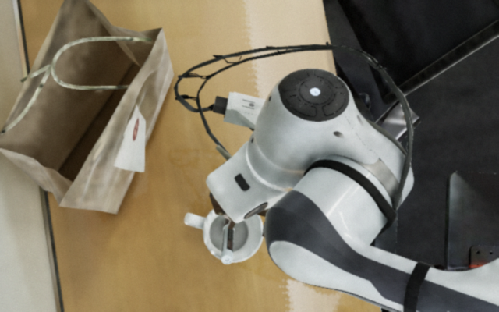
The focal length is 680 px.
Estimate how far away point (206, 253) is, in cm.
114.4
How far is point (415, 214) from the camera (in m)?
2.04
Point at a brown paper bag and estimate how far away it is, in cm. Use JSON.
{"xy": [75, 86], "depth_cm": 79.7}
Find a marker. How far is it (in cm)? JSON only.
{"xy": [226, 245], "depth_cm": 105.7}
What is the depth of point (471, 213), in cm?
128.3
